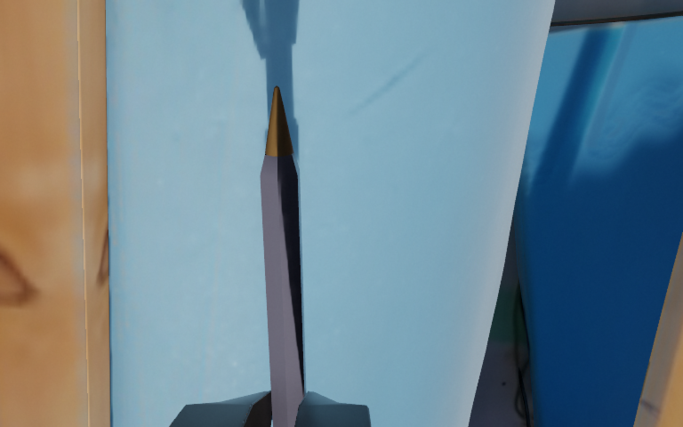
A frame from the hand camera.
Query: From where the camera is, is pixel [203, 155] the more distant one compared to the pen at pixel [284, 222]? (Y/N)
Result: Y.
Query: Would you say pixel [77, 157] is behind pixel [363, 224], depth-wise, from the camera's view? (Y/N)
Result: N.
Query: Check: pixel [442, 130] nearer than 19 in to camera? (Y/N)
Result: Y.
